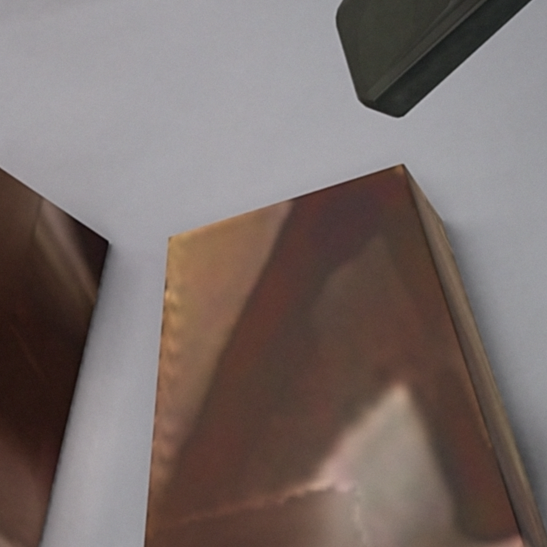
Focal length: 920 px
### Measure the straight-line distance from the spot at pixel (492, 38) to the spot at pixel (543, 5). Report lengths in m.
about 0.020 m

### Of the spot at pixel (492, 38) and the spot at pixel (385, 416), which is a longer way from the camera?
the spot at pixel (492, 38)

### How far does the camera sit from the spot at pixel (358, 527)? Report lengths in m.
about 0.236 m

### what depth is the spot at pixel (543, 5) at
Report lengths in m.
about 0.318 m

### how far away is the spot at pixel (252, 198) from the camera in this shot
Report lengths in m.
about 0.342 m

### depth from camera for the spot at pixel (222, 466)
Report lengths in m.
about 0.259 m

### What's the distance to the spot at pixel (19, 410) from the camera position? Report lengths in m.
about 0.318 m

